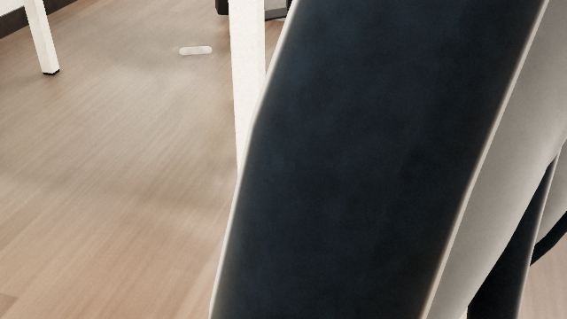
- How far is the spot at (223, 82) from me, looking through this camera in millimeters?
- Close to 2046 millimeters.
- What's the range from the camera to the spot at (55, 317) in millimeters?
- Looks like 1119 millimeters.
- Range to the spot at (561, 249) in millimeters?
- I'd say 1309 millimeters.
